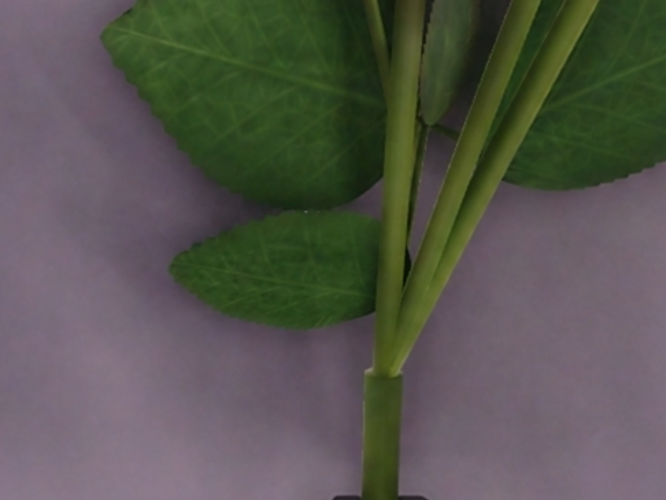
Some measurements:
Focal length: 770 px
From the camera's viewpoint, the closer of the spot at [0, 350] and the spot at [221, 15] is the spot at [221, 15].
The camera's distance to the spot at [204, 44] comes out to 93 mm.
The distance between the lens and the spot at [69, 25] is 108 mm.
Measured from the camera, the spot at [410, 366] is 125 mm away.
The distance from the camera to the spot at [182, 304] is 120 mm.
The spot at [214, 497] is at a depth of 129 mm.
